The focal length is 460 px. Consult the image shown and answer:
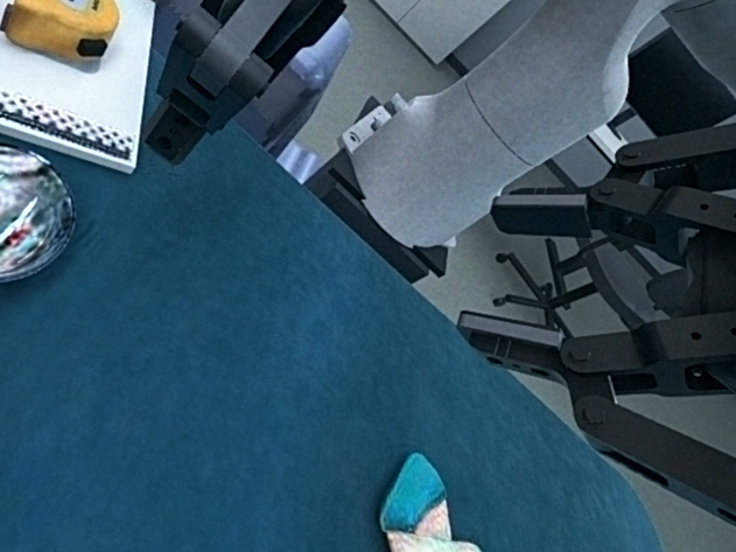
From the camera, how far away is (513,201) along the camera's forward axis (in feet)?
0.68

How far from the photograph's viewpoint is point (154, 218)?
281 millimetres

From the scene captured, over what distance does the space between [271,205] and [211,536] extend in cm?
22.8

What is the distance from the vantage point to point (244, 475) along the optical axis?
0.26 metres

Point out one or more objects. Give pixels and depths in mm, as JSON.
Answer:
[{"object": "yellow tape measure", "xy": [64, 5], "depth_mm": 240}, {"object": "ladle", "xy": [34, 222], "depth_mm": 216}]

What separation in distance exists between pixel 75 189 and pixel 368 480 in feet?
0.87

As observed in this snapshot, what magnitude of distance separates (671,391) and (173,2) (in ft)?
1.71

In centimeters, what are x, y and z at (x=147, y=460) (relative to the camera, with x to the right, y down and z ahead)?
(-11.1, 8.9, 22.7)

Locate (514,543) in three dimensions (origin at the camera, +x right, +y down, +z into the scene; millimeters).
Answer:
(108, 202, 414)

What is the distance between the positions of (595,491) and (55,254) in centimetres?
55.9

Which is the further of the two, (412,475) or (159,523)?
(412,475)

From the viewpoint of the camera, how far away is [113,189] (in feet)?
0.87

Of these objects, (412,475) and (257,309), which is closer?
(257,309)

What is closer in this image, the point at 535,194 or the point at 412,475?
the point at 535,194

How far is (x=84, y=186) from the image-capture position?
0.25 m

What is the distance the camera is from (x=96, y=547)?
0.20 meters

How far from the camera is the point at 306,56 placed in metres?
0.47

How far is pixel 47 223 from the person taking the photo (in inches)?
8.48
